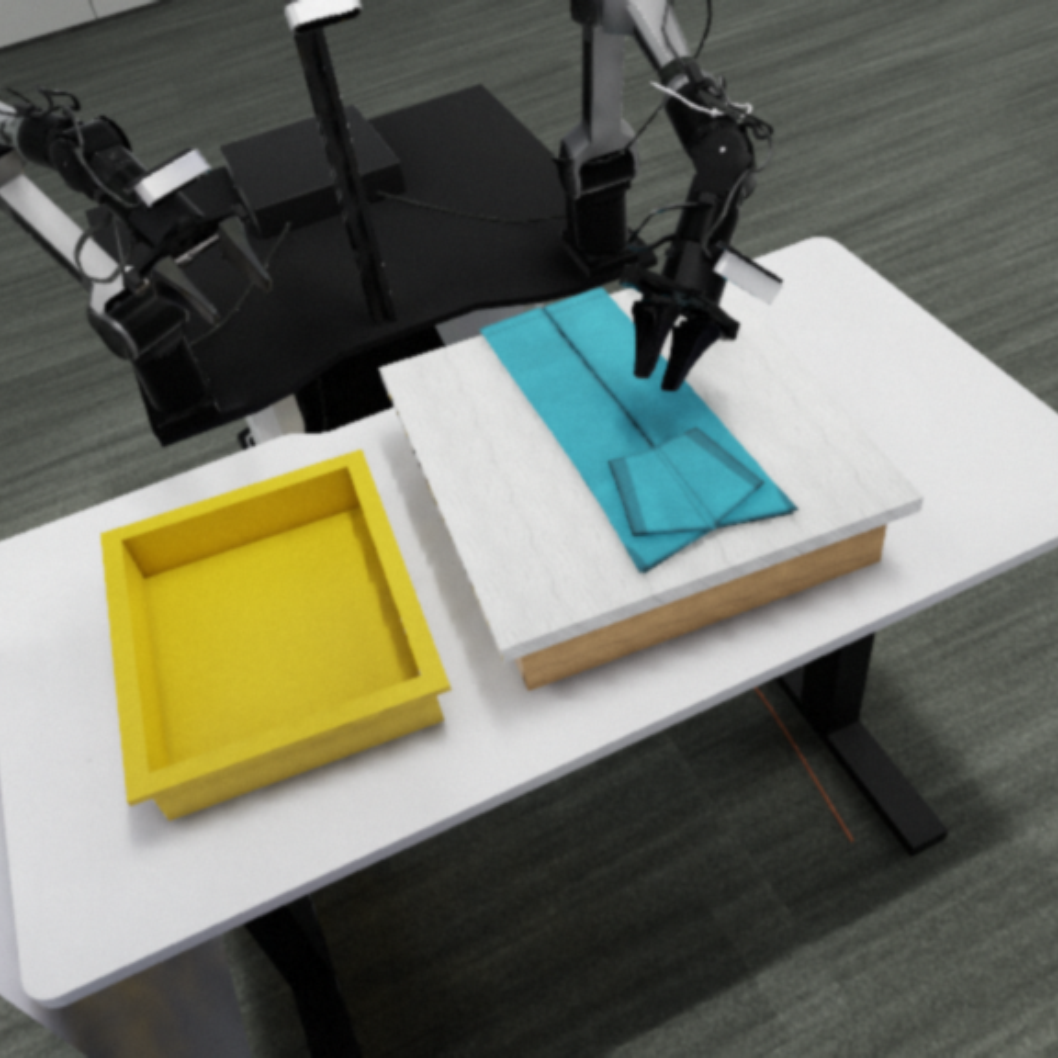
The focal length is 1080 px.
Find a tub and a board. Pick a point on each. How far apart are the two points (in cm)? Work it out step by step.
Tub: pixel (217, 686), depth ≈ 111.0 cm
Board: pixel (529, 509), depth ≈ 108.4 cm
Difference in the image plane ≈ 36.8 cm
Depth difference = 111.0 − 108.4 = 2.6 cm
Distance = √(difference in the image plane² + depth difference²) = √(36.8² + 2.6²) = 36.9 cm
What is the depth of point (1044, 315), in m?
2.499
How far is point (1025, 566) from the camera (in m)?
2.020
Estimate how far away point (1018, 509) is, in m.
1.144
